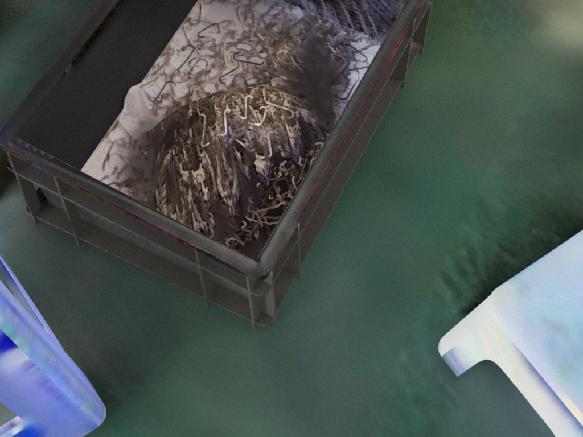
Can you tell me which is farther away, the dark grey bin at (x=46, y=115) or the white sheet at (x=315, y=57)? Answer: the white sheet
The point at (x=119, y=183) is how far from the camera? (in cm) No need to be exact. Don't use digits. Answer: eighty-five centimetres
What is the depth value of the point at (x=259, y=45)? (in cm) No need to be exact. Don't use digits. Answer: ninety-two centimetres
